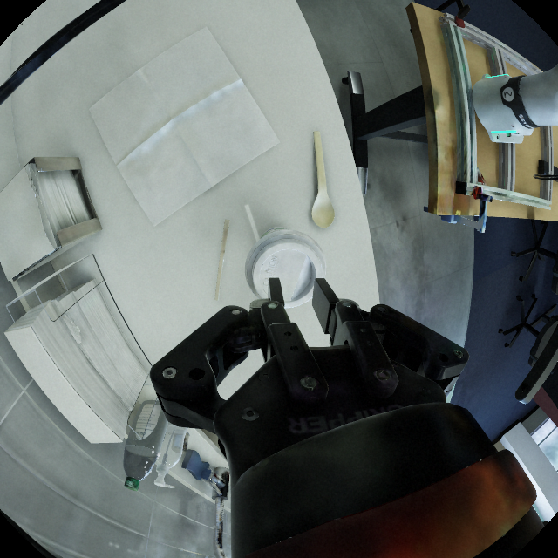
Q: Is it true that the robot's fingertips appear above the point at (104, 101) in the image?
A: no
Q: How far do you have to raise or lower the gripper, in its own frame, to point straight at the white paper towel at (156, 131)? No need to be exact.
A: up 16cm
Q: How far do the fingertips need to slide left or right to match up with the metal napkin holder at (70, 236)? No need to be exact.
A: left 29cm
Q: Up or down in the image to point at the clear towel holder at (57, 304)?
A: down
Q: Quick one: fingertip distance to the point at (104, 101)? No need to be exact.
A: 42cm
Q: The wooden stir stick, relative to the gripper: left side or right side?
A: left
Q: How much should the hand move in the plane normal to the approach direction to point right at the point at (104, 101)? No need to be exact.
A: left 27cm, then up 23cm
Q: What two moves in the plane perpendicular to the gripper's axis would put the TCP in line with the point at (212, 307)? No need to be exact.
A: left 11cm, then down 13cm
